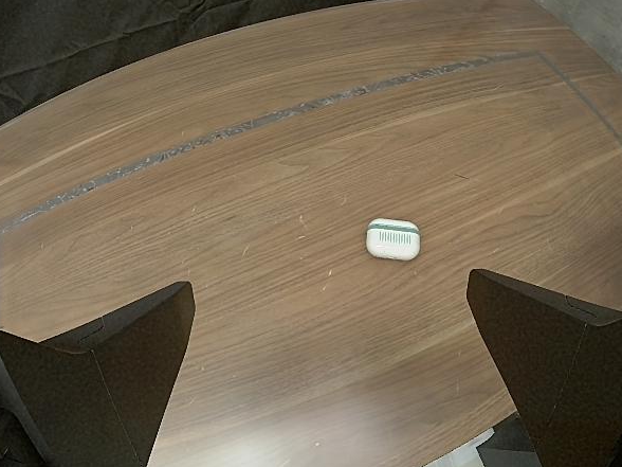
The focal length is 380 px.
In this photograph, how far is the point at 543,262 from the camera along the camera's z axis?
407 mm

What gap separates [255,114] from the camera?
0.517 meters

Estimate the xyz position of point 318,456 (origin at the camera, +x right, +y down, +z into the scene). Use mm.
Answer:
(10, 211, 315)

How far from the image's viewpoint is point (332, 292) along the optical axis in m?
0.394

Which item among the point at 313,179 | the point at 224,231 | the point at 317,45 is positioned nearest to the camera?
the point at 224,231

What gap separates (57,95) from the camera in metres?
0.592

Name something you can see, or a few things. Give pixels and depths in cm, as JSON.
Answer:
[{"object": "white earbud case", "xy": [390, 232], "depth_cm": 40.2}]

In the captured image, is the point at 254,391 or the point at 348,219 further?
the point at 348,219

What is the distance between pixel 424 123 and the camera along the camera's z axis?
20.04 inches

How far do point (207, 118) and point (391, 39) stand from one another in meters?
0.361

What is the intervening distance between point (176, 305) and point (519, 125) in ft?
1.922

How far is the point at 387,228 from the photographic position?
0.404m

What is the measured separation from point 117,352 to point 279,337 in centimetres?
31.5

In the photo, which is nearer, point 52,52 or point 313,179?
point 313,179

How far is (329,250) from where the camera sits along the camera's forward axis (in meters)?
0.417

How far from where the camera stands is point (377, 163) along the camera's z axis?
0.474 metres

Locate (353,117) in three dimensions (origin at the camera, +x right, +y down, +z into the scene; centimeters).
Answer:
(6.1, -16.4, 51.3)

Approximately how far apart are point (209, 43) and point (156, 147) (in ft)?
0.840
